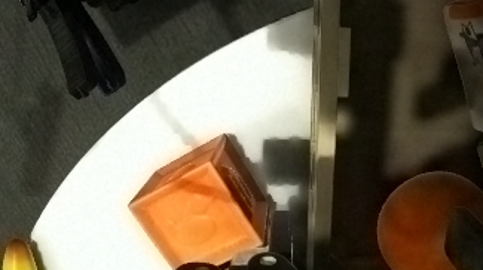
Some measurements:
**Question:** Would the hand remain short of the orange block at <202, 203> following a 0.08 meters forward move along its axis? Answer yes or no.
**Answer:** No.

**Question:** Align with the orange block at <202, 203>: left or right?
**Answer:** Left.

